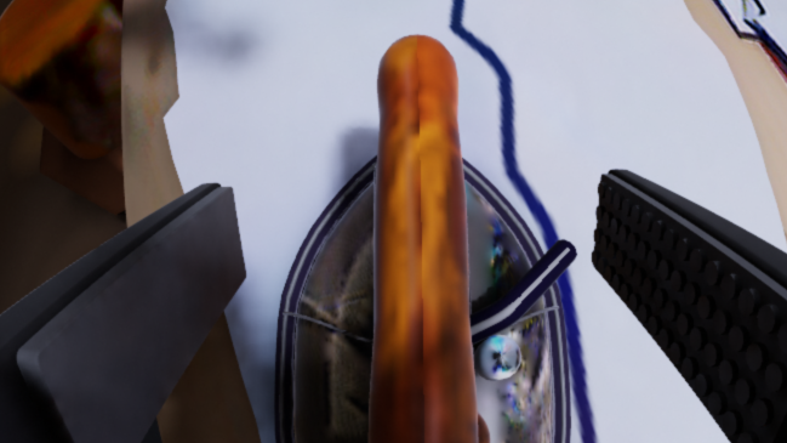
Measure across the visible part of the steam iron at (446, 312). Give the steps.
Actual size ≈ 14.7 cm
Opposite edges: (280, 307), (563, 316)
Apparent size = √((563 - 280)² + (316 - 307)²) = 283 px
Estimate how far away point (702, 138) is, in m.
0.282
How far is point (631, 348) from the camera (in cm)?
24.8
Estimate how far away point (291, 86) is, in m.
0.297
